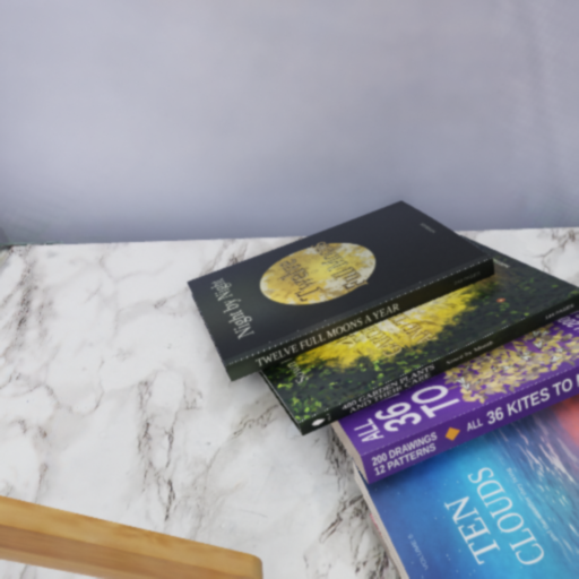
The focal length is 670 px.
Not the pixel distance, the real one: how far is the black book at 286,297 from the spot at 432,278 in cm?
11.3 cm

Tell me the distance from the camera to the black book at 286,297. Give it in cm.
52.9 cm

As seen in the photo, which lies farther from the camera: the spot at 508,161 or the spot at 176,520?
The spot at 508,161

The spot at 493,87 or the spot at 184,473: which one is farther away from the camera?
The spot at 493,87

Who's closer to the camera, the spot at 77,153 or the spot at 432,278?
The spot at 432,278

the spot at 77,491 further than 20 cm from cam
Yes

